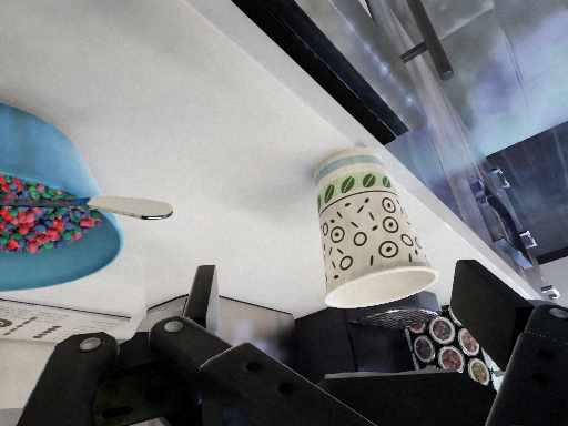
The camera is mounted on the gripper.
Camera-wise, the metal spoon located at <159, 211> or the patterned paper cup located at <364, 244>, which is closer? the metal spoon
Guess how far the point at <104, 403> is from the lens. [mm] 99 millimeters
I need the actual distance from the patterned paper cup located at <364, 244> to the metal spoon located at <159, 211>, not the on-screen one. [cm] 15.4 centimeters
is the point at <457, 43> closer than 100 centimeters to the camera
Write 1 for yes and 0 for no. 0
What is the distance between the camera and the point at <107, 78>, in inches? 10.0 inches
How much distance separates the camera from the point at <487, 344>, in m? 0.137 meters
